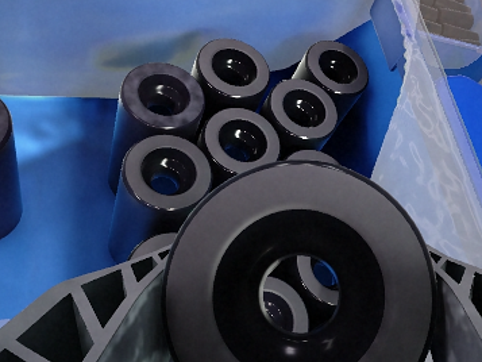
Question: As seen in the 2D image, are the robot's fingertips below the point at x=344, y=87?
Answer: Yes

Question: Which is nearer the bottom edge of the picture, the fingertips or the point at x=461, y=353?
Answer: The point at x=461, y=353

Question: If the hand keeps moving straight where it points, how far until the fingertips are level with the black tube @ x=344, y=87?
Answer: 278 mm

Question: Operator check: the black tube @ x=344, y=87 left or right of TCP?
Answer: Right

